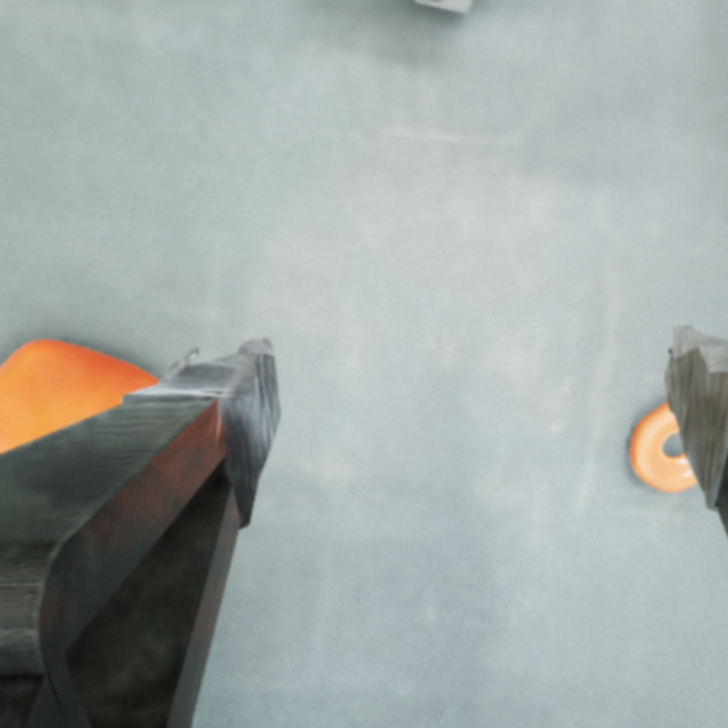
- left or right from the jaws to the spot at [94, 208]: Left
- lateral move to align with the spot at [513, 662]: Right: 1.5 cm
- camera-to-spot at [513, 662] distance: 27.1 cm
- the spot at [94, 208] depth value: 23.8 cm
